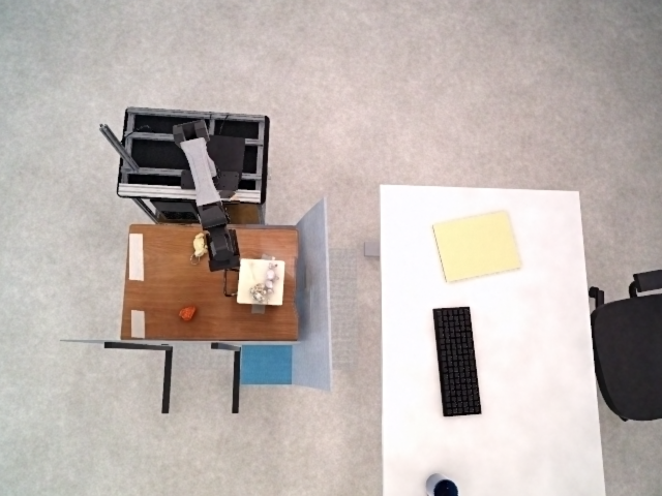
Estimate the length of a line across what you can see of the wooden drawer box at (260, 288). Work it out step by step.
Physical span ≈ 20.7 cm
Edges: (258, 313), (263, 254)
Apparent span = √((263 − 258)² + (313 − 254)²) = 59 px
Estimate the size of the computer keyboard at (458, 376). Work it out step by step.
Physical span ≈ 35.6 cm
Edges: (451, 308), (462, 415)
Apparent span = √((462 − 451)² + (415 − 308)²) = 108 px
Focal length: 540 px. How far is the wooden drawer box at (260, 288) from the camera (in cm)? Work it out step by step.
Depth = focal length × physical span ÷ apparent span = 540 × 20.7 ÷ 59 = 189.5 cm
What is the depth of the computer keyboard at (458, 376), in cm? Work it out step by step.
Depth = focal length × physical span ÷ apparent span = 540 × 35.6 ÷ 108 = 178.0 cm
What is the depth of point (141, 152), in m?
1.949
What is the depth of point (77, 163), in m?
2.582
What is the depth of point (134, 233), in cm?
188.5
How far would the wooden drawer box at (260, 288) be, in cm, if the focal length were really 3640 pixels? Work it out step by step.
Depth = focal length × physical span ÷ apparent span = 3640 × 20.7 ÷ 59 = 1277.1 cm
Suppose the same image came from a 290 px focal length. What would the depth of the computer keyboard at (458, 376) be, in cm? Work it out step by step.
Depth = focal length × physical span ÷ apparent span = 290 × 35.6 ÷ 108 = 95.6 cm
